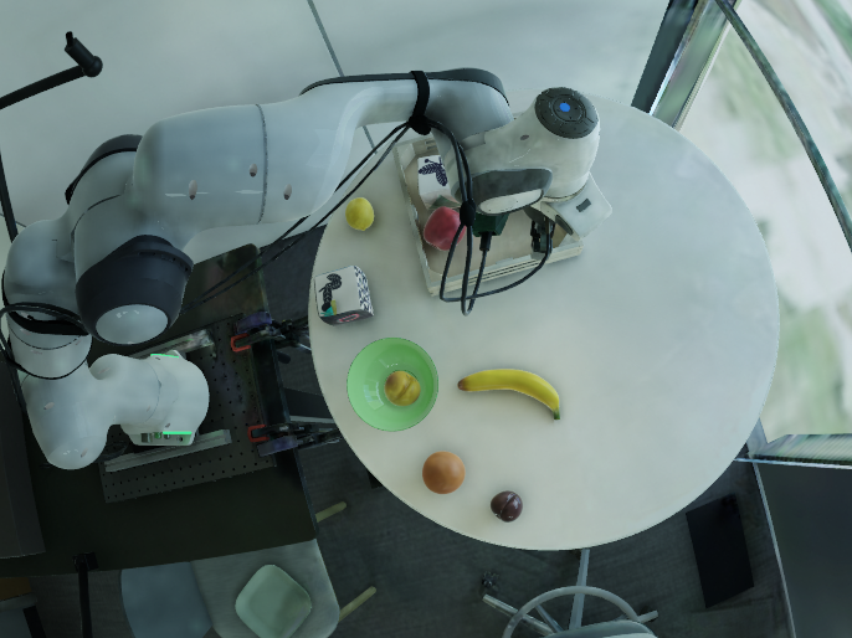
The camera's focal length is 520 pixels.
At what distance from the camera does the yellow banana appear? A rough figure will do.
85 centimetres
Which is closer: the printed cube at (340, 286), the pale green rounded square?
the printed cube
For the printed cube at (340, 286), is its width over 4 centimetres? (Y/N)
Y
